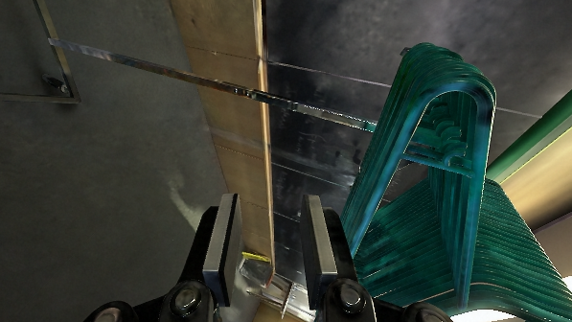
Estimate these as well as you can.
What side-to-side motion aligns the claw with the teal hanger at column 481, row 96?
I'd say 131 millimetres right.

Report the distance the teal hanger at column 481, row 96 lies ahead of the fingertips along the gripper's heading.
About 70 millimetres along the axis.

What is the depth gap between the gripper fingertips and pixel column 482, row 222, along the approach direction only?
Around 134 millimetres forward.

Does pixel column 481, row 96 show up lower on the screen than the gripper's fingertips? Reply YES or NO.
NO.

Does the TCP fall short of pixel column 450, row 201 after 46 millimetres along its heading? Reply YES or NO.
YES

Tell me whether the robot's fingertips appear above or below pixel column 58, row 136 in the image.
The robot's fingertips appear below pixel column 58, row 136 in the image.

